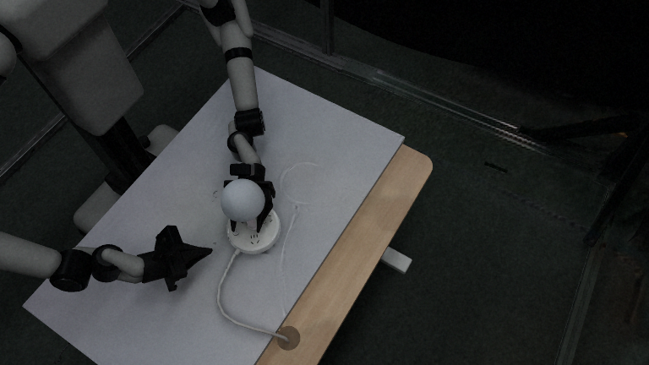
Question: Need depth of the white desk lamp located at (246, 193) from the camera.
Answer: around 37.6 inches

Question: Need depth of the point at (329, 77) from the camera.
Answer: around 85.3 inches

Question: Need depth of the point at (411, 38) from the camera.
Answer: around 85.7 inches

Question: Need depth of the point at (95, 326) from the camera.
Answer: around 41.0 inches

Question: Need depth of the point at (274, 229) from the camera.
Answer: around 43.4 inches

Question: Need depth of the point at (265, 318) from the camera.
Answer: around 40.9 inches

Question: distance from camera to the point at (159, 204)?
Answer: around 46.3 inches

